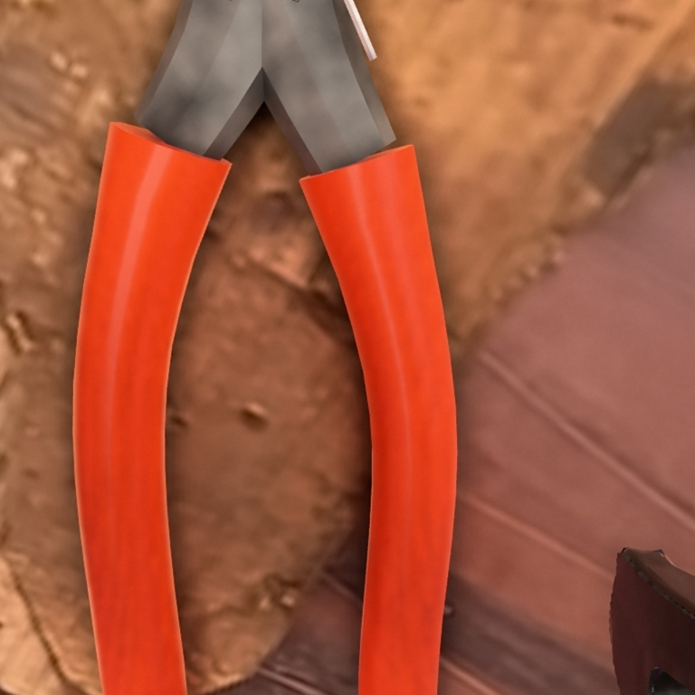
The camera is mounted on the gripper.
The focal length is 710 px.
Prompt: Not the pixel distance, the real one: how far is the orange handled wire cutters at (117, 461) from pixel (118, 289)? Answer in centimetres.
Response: Around 2.5 cm, point to point.

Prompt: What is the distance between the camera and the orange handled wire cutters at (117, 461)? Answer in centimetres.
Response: 9.9 cm, roughly.

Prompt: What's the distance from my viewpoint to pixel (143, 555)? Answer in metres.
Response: Maybe 0.105 m.

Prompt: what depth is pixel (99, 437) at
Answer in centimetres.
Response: The camera is 9.8 cm from pixel (99, 437).

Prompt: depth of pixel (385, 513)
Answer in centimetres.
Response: Around 10.3 cm.

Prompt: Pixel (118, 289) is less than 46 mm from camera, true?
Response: nope

